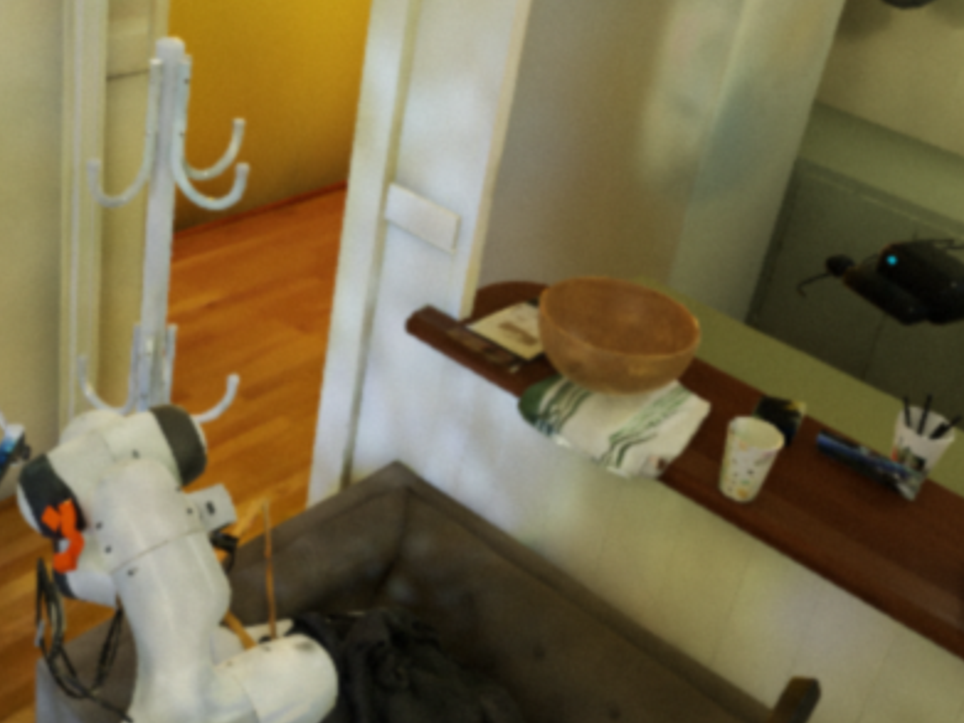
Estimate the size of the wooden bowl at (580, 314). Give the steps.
Physical size ≈ 28.4 cm
Edges: (540, 336), (699, 336)
Size in the image = 699 − 540 = 159 px
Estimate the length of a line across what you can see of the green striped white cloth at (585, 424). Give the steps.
Physical size ≈ 28.6 cm
Edges: (525, 421), (694, 432)
Size in the image = √((694 − 525)² + (432 − 421)²) = 169 px
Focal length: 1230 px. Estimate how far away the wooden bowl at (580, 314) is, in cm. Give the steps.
Distance = focal length × physical size / size in the image = 1230 × 28.4 / 159 = 219.7 cm
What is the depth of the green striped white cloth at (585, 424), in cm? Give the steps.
Distance = focal length × physical size / size in the image = 1230 × 28.6 / 169 = 208.2 cm
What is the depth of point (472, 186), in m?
2.156
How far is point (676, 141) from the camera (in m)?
3.332
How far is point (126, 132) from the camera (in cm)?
298.7
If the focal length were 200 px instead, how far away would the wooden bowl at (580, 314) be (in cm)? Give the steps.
Distance = focal length × physical size / size in the image = 200 × 28.4 / 159 = 35.7 cm
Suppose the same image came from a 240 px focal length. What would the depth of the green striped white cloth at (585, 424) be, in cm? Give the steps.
Distance = focal length × physical size / size in the image = 240 × 28.6 / 169 = 40.6 cm
